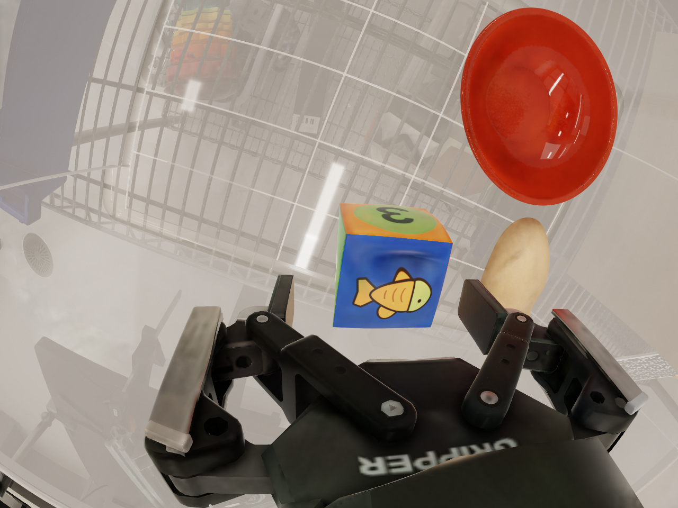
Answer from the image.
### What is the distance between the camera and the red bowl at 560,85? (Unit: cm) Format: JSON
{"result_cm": 22.1}

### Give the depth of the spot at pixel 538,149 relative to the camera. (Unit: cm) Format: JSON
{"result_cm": 25.1}

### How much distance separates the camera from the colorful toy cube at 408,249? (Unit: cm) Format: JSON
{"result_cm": 21.4}

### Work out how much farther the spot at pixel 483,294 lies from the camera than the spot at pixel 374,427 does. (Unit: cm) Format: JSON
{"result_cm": 7.2}

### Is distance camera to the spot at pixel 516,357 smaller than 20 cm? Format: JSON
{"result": true}

